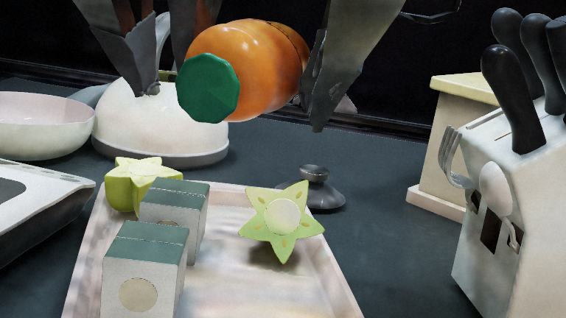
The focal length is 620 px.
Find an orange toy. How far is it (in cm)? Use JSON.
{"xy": [253, 53], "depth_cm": 20.7}
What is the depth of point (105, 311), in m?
0.297
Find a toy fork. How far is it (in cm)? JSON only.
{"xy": [449, 140], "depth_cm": 36.2}
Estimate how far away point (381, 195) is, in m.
0.540
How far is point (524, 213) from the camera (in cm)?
30.7
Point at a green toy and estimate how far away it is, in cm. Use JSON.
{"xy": [280, 218], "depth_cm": 37.4}
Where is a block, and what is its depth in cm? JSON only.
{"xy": [149, 230], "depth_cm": 32.1}
